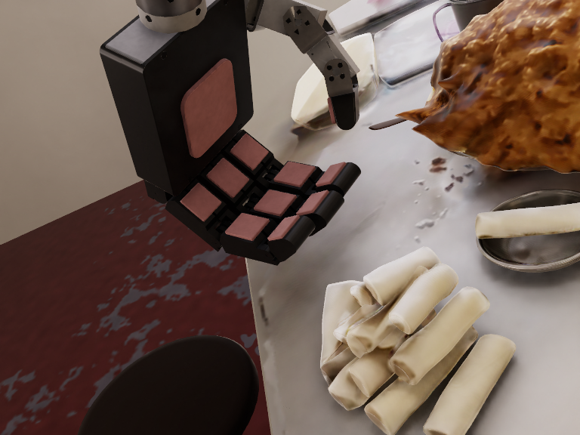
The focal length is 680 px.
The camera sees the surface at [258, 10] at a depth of 505 millimetres.
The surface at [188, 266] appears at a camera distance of 2390 millimetres.
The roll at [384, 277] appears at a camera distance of 423 millimetres.
